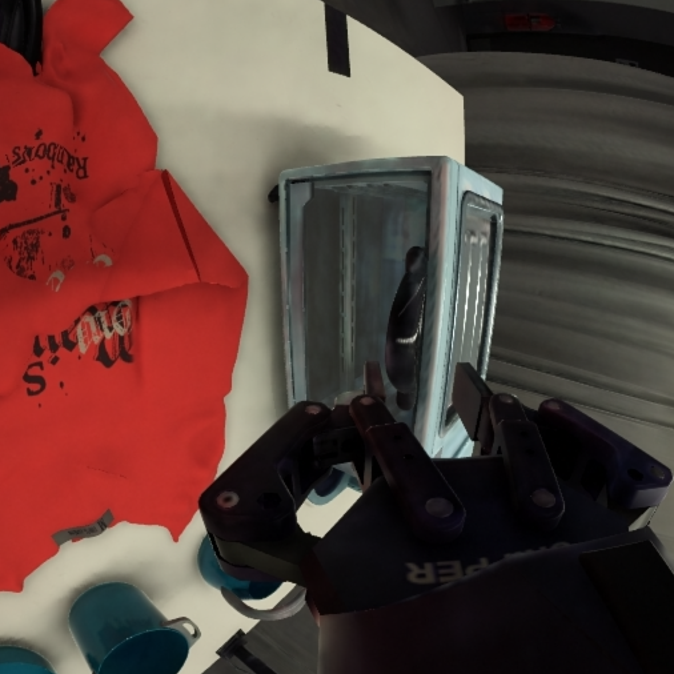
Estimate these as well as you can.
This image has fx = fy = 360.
Depth comparison between the teal pot at pixel (131, 632) and the grey metal tray at pixel (470, 316): which is farther? Format: JSON

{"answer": "grey metal tray"}

Which is more close to camera, the spot at pixel (147, 164) or the spot at pixel (337, 398)? Format: JSON

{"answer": "spot at pixel (337, 398)"}

Let me know the depth of the spot at pixel (220, 609). Report lengths in inches. Format: JSON

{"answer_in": 15.6}

which is nearer, the spot at pixel (538, 216) or the spot at pixel (209, 649)
Format: JSON

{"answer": "spot at pixel (209, 649)"}

hey which is further back, the spot at pixel (472, 617) or the spot at pixel (120, 136)
Format: JSON

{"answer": "spot at pixel (120, 136)"}

What distance separates the teal pot at pixel (131, 632) from the grey metal tray at pixel (470, 316) (inches)? Format: JSON

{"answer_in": 17.9}

